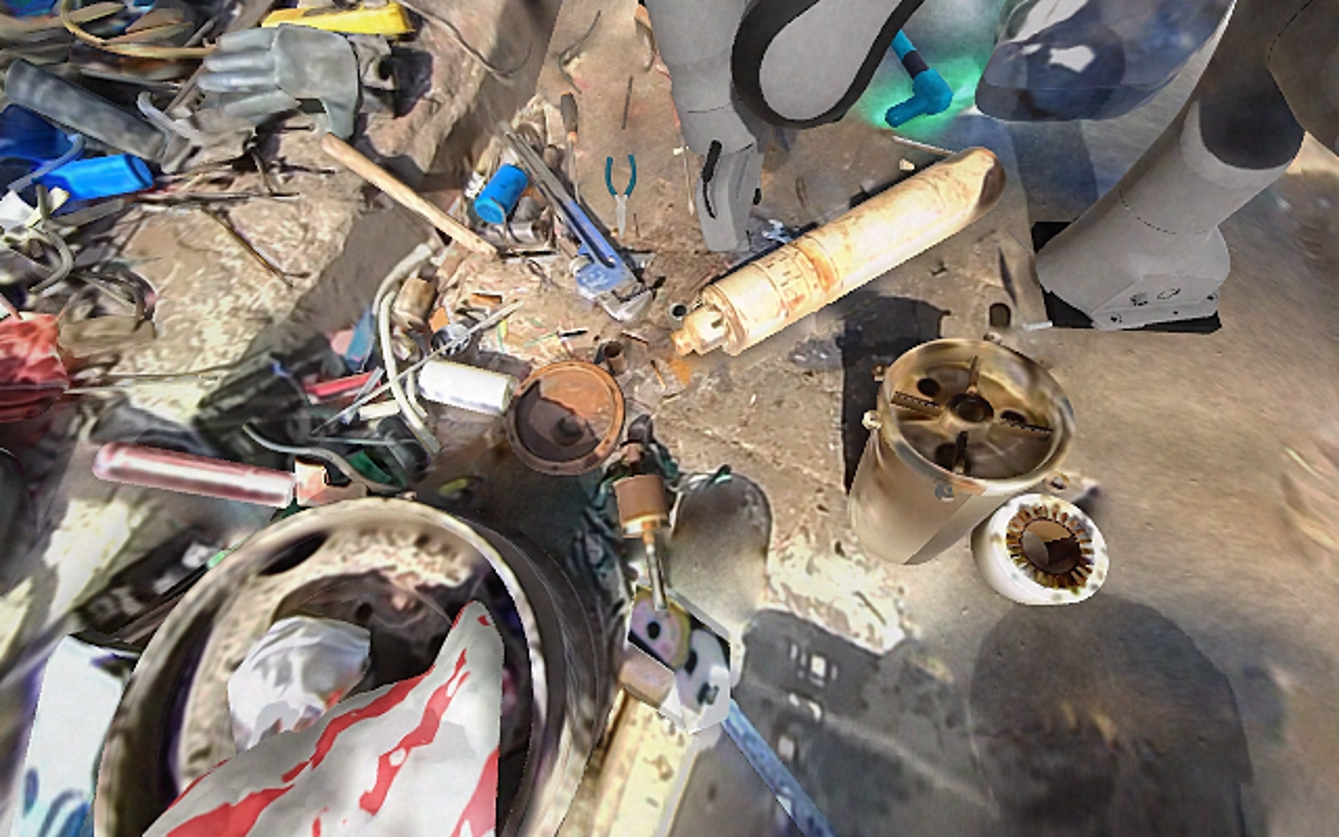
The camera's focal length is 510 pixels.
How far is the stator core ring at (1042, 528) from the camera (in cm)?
55.1
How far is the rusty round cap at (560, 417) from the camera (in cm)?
66.0
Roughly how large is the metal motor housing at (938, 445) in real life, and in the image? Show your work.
True span ≈ 21.0 cm
Opposite edges: (851, 483), (1064, 393)
Apparent span = sqrt((1064 - 851)^2 + (483 - 393)^2) = 231 px
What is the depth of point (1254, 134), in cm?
49.6
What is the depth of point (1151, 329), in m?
0.694
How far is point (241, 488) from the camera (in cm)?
56.9
